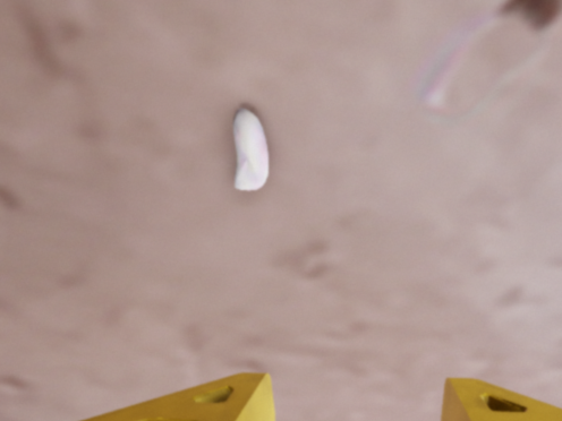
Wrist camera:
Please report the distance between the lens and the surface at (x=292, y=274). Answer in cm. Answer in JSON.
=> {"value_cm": 18.8}
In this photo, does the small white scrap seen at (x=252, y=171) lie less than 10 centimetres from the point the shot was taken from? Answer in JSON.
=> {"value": false}
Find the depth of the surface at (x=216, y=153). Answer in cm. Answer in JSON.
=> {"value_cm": 17.2}
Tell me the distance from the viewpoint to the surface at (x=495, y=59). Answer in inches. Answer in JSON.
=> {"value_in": 5.8}
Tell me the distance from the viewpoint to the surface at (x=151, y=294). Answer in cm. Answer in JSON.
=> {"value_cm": 20.0}
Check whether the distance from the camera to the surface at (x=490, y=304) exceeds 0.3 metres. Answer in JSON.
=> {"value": false}
